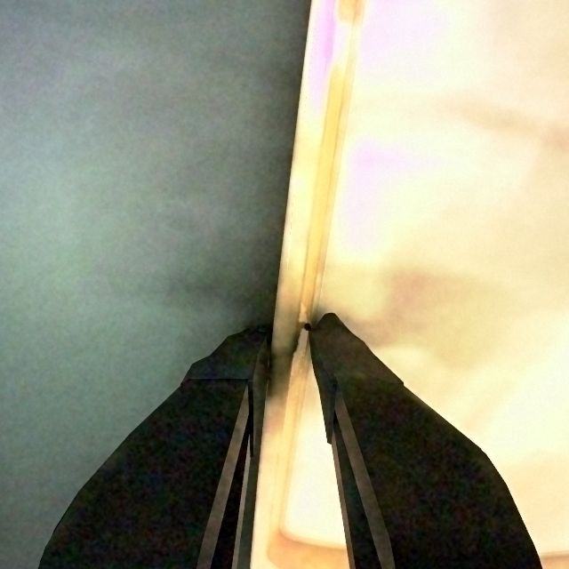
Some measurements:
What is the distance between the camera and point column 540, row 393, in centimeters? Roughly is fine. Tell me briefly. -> Looks like 16 centimetres.
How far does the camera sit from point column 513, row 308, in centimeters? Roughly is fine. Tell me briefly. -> 14 centimetres or so.
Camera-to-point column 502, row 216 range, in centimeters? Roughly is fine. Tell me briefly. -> It's roughly 13 centimetres from the lens.
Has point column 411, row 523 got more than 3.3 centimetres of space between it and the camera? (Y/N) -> Y.
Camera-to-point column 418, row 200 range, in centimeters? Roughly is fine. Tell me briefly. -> I'd say 13 centimetres.
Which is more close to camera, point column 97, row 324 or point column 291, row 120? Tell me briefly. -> The nearer one is point column 291, row 120.
